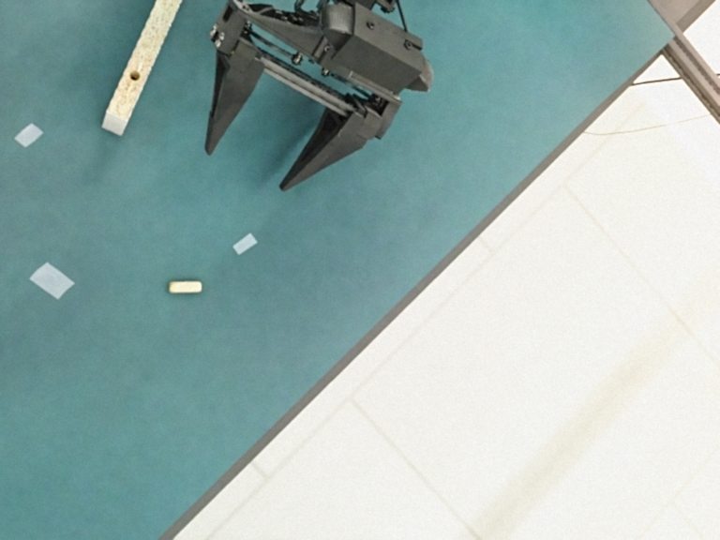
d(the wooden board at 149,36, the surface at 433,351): 97.1 centimeters
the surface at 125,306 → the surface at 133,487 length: 14.3 centimeters
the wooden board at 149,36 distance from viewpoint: 87.2 centimeters
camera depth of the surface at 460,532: 173.6 centimeters
